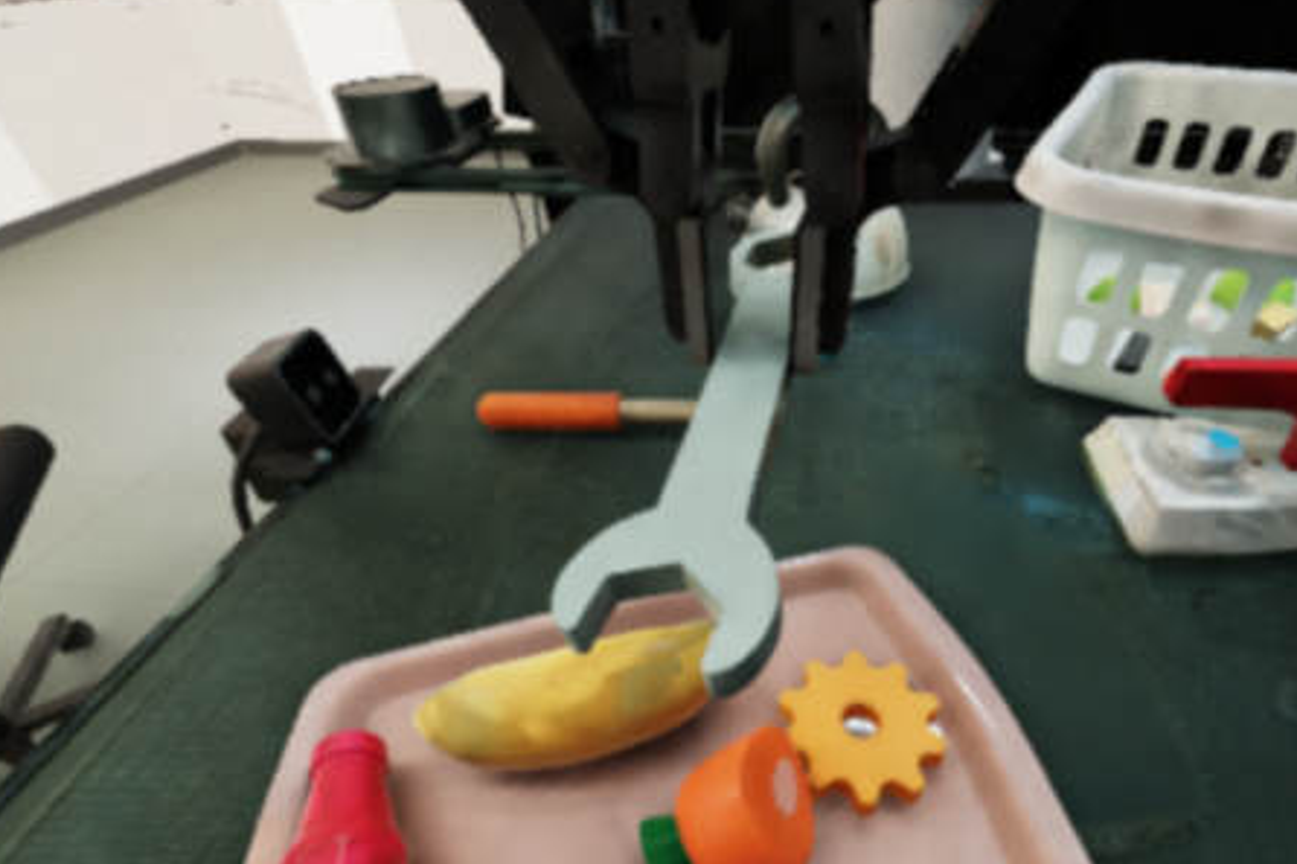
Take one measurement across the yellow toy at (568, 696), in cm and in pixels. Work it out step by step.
Real size ≈ 3.4 cm
Edge pixels: (557, 648), (584, 759)
Size in pixels = √((584 − 557)² + (759 − 648)²) = 114 px
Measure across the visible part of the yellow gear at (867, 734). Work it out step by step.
Real size ≈ 4.4 cm
Edge pixels: (843, 662), (887, 794)
Size in pixels = √((887 − 843)² + (794 − 662)²) = 139 px
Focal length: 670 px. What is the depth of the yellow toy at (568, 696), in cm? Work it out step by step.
Depth = focal length × real size ÷ size in pixels = 670 × 3.4 ÷ 114 = 20.0 cm
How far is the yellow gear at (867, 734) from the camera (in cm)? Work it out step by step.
Depth = focal length × real size ÷ size in pixels = 670 × 4.4 ÷ 139 = 21.2 cm
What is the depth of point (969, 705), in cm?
21.5
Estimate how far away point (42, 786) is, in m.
0.216
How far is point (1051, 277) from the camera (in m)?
0.333
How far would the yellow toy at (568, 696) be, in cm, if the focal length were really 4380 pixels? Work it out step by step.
Depth = focal length × real size ÷ size in pixels = 4380 × 3.4 ÷ 114 = 130.6 cm
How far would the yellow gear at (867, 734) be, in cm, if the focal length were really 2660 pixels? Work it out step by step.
Depth = focal length × real size ÷ size in pixels = 2660 × 4.4 ÷ 139 = 84.2 cm
